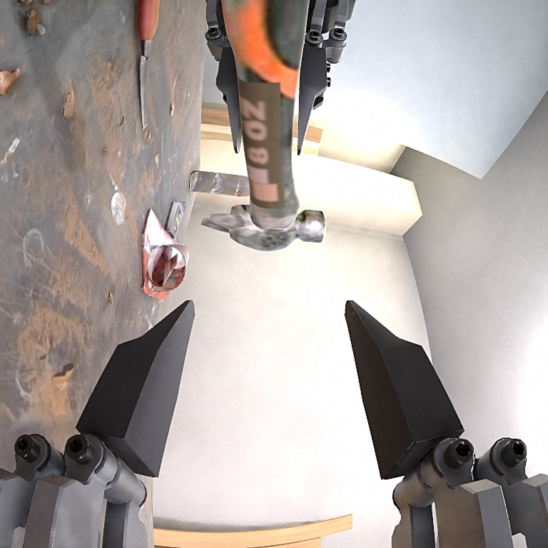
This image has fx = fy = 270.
Euclidean the rolled red brown sandpaper near x=157, y=268–the small printed box near x=172, y=222 ... 4.6 inches
est. distance the bottle near x=224, y=182 to the spot at x=163, y=193 ... 10.6 inches
the small printed box near x=172, y=222 observed depth ... 20.6 inches
depth to the bottle near x=224, y=182 ... 28.0 inches
the spot at x=379, y=327 z-depth ... 2.8 inches
the rolled red brown sandpaper near x=157, y=268 or the spot at x=93, y=373 nearer camera ... The spot at x=93, y=373
foreground pick, the spot at x=256, y=205 vs the spot at x=163, y=193 ... The spot at x=256, y=205
distant one of the spot at x=60, y=172, the spot at x=32, y=382 ... The spot at x=60, y=172
